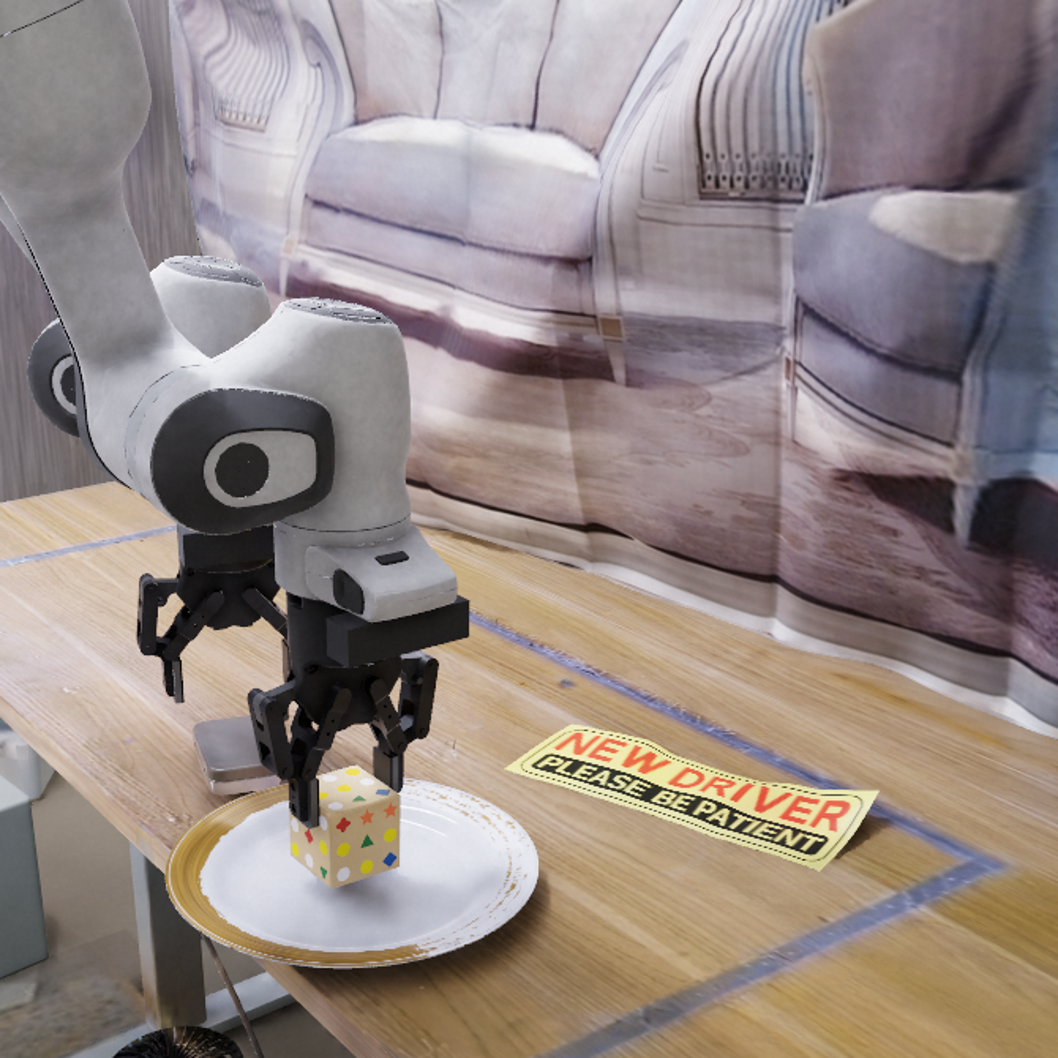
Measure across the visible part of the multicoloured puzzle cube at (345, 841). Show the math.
Actual span ~ 8.4 cm
Edges: (345, 769), (345, 884)
Apparent span = 884 - 769 = 115 px
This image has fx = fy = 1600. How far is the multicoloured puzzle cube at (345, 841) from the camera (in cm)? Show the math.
Depth = focal length * actual span / apparent span = 1600 * 8.4 / 115 = 116.9 cm
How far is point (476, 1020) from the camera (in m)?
0.990
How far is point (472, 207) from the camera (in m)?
1.720
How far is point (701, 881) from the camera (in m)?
1.134
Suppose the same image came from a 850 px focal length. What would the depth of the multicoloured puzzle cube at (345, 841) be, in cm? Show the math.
Depth = focal length * actual span / apparent span = 850 * 8.4 / 115 = 62.1 cm
